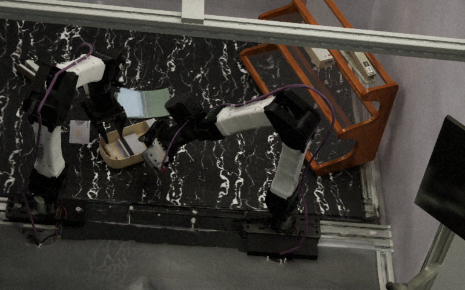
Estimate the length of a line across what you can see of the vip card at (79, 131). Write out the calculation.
Real size ≈ 5.4 cm
Edges: (69, 131), (89, 132)
Size in pixels = √((89 - 69)² + (132 - 131)²) = 20 px
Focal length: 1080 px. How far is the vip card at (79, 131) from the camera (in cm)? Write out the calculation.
Depth = focal length × real size / size in pixels = 1080 × 5.4 / 20 = 291.6 cm
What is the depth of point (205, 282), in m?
2.697
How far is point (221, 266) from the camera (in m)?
2.735
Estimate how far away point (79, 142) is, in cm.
295.4
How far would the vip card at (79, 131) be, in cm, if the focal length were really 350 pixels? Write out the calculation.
Depth = focal length × real size / size in pixels = 350 × 5.4 / 20 = 94.5 cm
